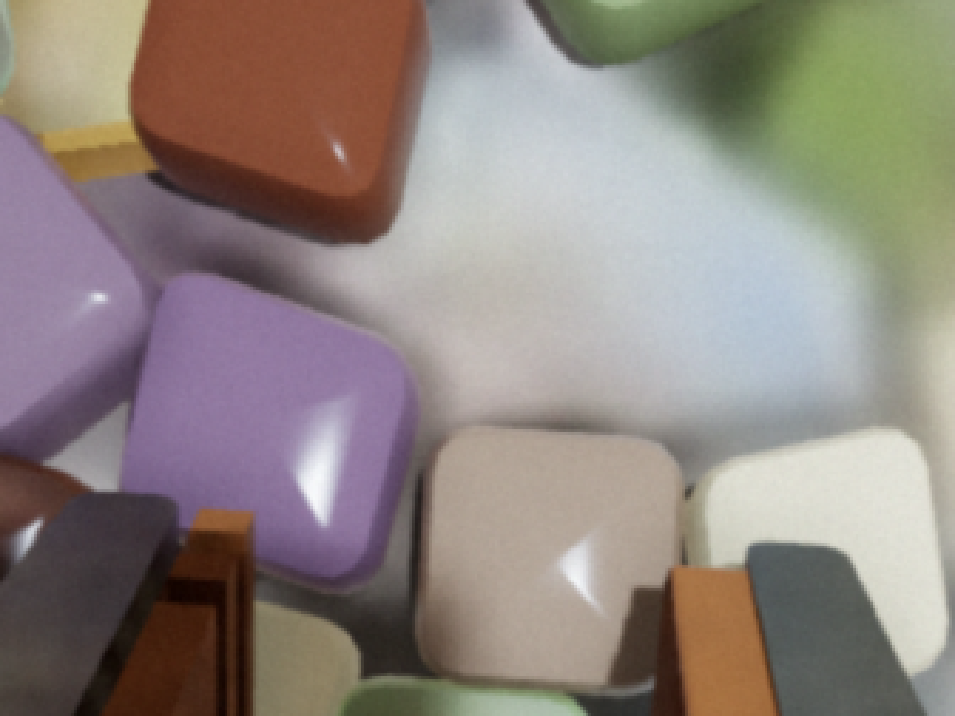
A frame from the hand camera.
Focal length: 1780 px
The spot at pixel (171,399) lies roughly 1.8 centimetres from the fingertips.
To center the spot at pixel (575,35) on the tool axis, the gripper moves 0.5 centimetres to the right and 2.3 centimetres up.
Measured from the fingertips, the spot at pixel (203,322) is 2.0 centimetres away.
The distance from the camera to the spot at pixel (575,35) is 8.2 centimetres.
